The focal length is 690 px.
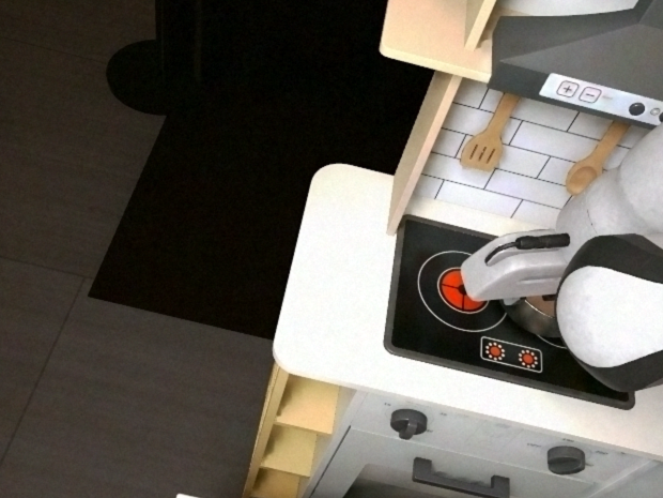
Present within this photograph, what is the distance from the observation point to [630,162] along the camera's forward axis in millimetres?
503

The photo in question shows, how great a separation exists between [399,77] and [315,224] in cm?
88.9

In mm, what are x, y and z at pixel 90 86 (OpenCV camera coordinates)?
(-571, -385, 1623)

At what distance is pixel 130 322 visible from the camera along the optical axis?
1283 millimetres

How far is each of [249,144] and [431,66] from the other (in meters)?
1.062

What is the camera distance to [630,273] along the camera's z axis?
0.406 m

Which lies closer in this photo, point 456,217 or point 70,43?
point 456,217

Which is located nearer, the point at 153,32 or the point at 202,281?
the point at 202,281

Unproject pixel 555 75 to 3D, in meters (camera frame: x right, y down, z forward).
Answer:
(0.182, -0.141, 0.566)

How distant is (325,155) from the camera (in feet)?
5.338

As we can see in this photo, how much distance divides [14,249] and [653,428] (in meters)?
1.150

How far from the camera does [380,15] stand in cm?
151.7

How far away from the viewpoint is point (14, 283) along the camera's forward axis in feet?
4.217

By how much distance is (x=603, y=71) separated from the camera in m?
0.566

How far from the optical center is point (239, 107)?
166.7cm

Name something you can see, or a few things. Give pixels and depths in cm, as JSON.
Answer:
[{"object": "oven knob", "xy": [567, 457], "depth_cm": 73.5}, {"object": "wooden slotted spatula", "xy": [504, 107], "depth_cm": 70.2}]

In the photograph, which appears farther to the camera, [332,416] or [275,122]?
[275,122]

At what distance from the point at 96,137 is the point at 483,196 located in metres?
1.014
